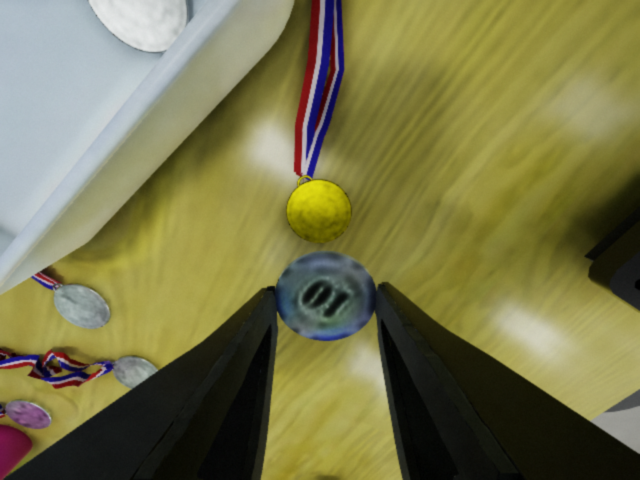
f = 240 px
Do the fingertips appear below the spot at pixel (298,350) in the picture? No.
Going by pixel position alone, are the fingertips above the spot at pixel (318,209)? No.
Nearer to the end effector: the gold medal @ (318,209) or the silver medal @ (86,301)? The gold medal.
